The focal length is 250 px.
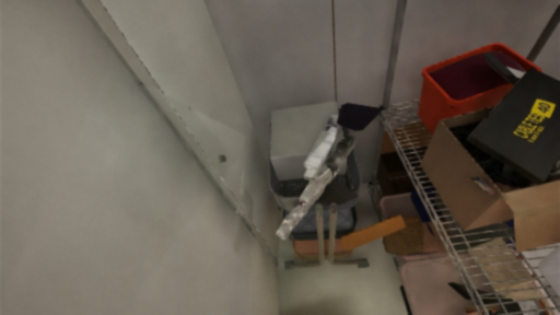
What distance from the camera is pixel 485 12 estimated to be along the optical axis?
0.824 meters

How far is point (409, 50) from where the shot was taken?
92.1 cm

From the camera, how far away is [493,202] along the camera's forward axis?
537mm

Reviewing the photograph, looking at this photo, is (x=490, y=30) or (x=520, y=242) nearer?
(x=520, y=242)

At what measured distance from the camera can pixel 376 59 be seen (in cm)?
94.5

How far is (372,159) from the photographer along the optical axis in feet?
4.682

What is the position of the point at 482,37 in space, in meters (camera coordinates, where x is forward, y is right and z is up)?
(0.890, 0.731, 0.432)

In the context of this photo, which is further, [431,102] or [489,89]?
[431,102]

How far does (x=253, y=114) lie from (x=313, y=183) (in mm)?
534

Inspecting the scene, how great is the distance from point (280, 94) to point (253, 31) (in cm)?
28.2

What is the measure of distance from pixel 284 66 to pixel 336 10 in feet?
0.841

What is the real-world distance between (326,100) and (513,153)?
683 millimetres

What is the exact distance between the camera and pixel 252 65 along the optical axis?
94.8 cm

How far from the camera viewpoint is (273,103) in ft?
3.590

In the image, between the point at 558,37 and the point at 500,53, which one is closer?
the point at 500,53

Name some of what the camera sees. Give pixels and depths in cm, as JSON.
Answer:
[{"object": "wrapped bars", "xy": [318, 173], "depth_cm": 75.0}, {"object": "flat black box", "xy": [536, 151], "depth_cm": 51.4}]

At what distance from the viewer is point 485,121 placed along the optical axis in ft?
1.805

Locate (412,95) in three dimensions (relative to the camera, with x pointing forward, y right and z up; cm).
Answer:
(108.2, 58.2, 27.1)
